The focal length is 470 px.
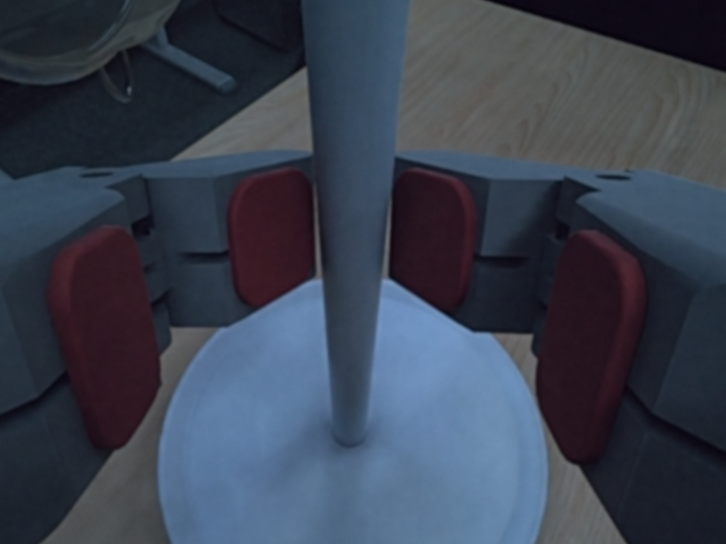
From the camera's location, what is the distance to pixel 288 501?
22.6 cm

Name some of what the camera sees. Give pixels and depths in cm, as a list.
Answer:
- white hook stand (304, 526): 22.0 cm

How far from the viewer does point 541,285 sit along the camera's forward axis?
0.318 ft

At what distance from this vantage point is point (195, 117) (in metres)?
1.527

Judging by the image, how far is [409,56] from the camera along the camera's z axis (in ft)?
1.918

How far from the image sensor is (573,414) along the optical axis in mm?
64

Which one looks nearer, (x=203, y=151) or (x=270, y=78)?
(x=203, y=151)

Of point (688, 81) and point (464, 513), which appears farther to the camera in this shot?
point (688, 81)

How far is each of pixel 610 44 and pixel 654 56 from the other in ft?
0.171

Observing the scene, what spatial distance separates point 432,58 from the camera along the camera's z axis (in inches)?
22.96

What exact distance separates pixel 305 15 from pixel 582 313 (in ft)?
0.216

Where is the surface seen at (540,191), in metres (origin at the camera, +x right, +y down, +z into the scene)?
(0.034, -0.015, 0.094)

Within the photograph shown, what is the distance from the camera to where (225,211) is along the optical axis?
0.323 feet

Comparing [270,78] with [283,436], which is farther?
[270,78]

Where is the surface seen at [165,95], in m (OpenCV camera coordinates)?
(-0.672, -0.592, 1.597)

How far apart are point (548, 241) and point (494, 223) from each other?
0.036 feet

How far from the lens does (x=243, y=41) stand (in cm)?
183.3

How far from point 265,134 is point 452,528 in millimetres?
399
